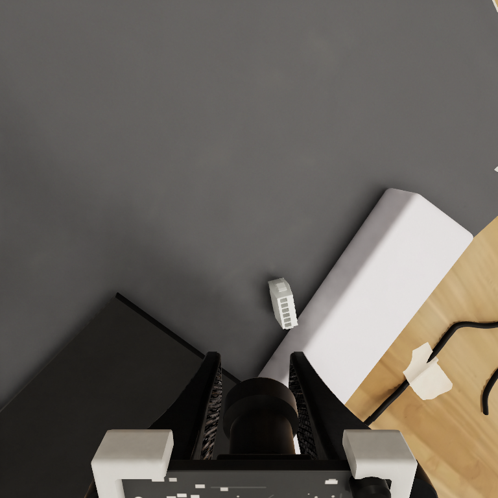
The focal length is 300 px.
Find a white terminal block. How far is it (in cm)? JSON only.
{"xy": [280, 286], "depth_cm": 18.4}
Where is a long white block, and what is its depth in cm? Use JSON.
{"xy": [367, 320], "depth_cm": 18.8}
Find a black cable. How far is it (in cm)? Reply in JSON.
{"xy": [466, 324], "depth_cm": 24.1}
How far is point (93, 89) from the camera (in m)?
0.149
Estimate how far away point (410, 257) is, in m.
0.179
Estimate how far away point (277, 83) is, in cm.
16.4
